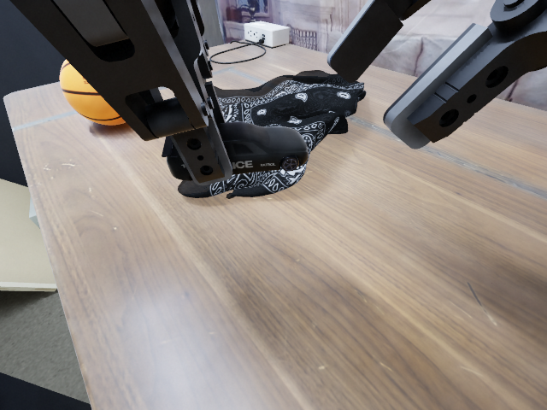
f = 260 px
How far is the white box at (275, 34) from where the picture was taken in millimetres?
779 millimetres
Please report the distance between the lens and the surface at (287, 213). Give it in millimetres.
305 millimetres
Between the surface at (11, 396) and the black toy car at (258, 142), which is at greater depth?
The surface at (11, 396)
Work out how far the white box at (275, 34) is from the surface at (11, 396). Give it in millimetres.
1027 millimetres
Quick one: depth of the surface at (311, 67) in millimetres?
670 millimetres
